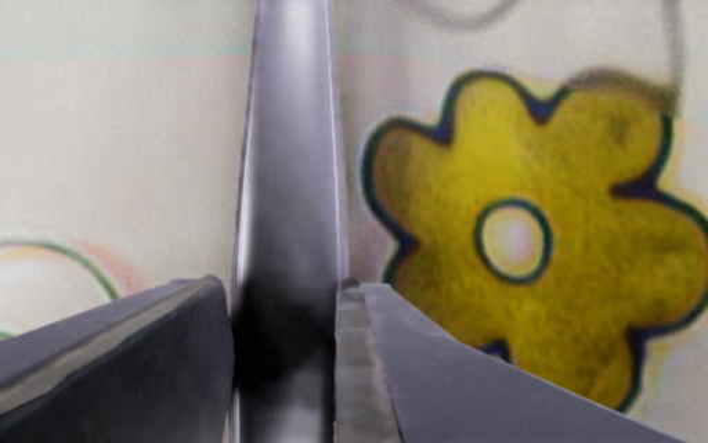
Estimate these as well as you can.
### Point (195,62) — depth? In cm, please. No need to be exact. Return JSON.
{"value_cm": 12}

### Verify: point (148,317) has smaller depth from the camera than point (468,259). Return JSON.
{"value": true}

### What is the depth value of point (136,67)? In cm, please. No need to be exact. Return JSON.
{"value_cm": 12}

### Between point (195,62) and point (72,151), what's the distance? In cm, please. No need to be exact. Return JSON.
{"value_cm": 2}

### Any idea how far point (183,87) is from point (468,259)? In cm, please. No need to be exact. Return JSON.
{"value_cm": 5}

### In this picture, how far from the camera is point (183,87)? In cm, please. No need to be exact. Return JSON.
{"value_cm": 12}

